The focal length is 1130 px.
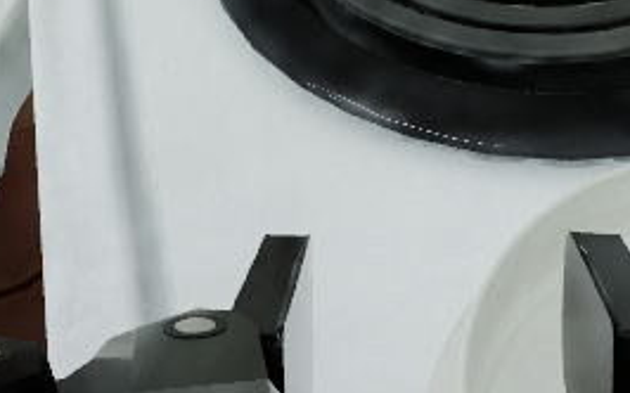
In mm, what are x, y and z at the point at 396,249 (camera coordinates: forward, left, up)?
(249, -18, -12)

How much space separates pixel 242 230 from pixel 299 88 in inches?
1.82

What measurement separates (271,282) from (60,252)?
0.414 ft

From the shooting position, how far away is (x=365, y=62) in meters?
0.276

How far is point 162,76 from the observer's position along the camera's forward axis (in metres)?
0.288

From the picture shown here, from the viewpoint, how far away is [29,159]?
1.480m

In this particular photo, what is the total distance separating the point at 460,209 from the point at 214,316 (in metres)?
0.154

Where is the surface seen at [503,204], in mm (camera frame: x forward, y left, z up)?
(255, -43, -2)

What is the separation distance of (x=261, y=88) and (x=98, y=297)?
0.074 metres

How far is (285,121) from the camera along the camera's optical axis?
27.6cm

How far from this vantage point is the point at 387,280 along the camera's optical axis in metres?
0.244

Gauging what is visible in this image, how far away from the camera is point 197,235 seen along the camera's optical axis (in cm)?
25.4

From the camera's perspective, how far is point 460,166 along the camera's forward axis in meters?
0.264

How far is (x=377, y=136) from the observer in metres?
0.271

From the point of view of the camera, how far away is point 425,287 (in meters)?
0.243

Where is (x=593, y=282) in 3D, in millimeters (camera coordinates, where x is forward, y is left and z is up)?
(123, -30, -9)
